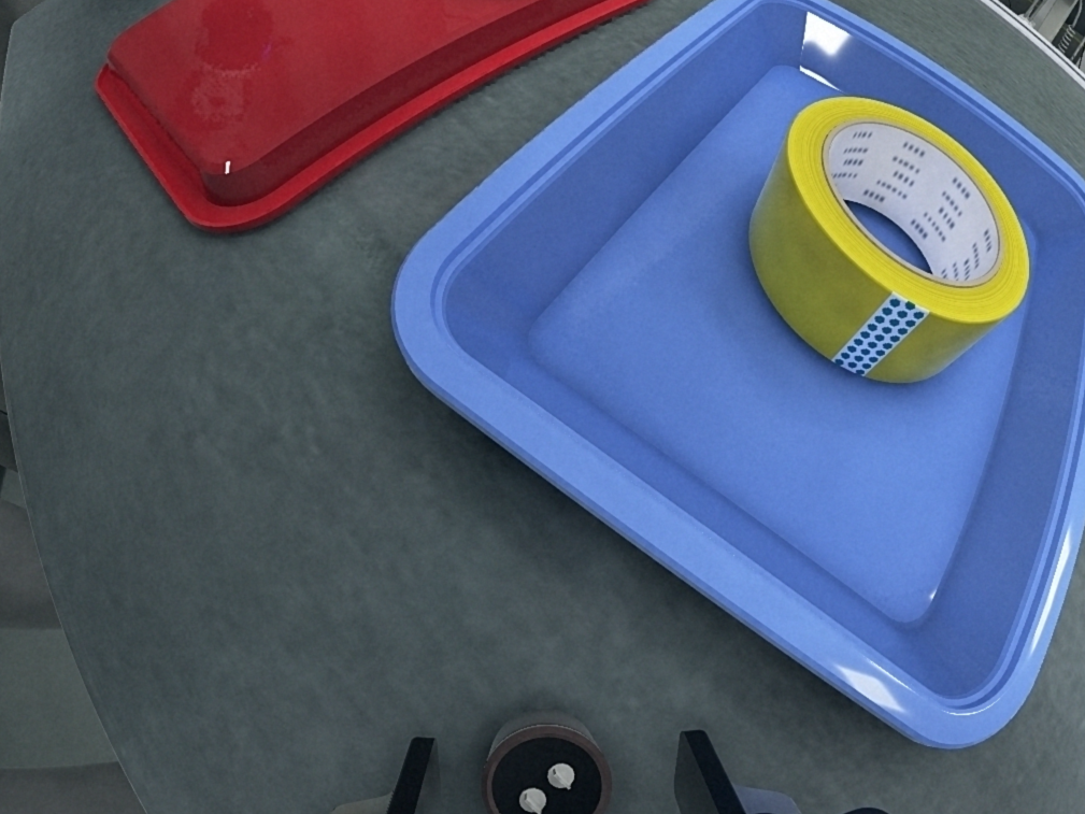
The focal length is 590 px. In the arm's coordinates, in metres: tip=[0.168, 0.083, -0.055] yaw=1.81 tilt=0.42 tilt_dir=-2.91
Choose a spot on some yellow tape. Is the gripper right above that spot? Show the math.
Yellow tape: pixel (884, 146)
Where the gripper would land: (553, 738)
Offset right in the picture ≈ 0.142 m
Offset up in the picture ≈ 0.209 m
Picture right, in the arm's axes = (cos(yaw), sin(yaw)) = (cos(1.81), sin(1.81)) = (-0.237, 0.972)
Picture up, in the arm's axes = (-sin(yaw), cos(yaw)) = (-0.972, -0.237)
Move = offset right × picture right + offset up × picture up = 0.142 × (-0.237, 0.972) + 0.209 × (-0.972, -0.237) = (-0.237, 0.088) m
Goal = tip + move = (0.168, 0.083) + (-0.237, 0.088) = (-0.069, 0.171) m
Distance to move = √((-0.237)² + 0.088²) = 0.253 m
Lined up (within 0.02 m)? 0.253 ≥ 0.02, so no
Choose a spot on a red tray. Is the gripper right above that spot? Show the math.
Red tray: pixel (353, 0)
Where the gripper would land: (553, 738)
Offset right in the picture ≈ -0.105 m
Offset up in the picture ≈ 0.344 m
Picture right, in the arm's axes = (cos(yaw), sin(yaw)) = (cos(1.81), sin(1.81)) = (-0.237, 0.972)
Picture up, in the arm's axes = (-sin(yaw), cos(yaw)) = (-0.972, -0.237)
Move = offset right × picture right + offset up × picture up = -0.105 × (-0.237, 0.972) + 0.344 × (-0.972, -0.237) = (-0.309, -0.184) m
Goal = tip + move = (0.168, 0.083) + (-0.309, -0.184) = (-0.141, -0.101) m
Distance to move = √((-0.309)² + (-0.184)²) = 0.360 m
Lined up (within 0.02 m)? 0.360 ≥ 0.02, so no
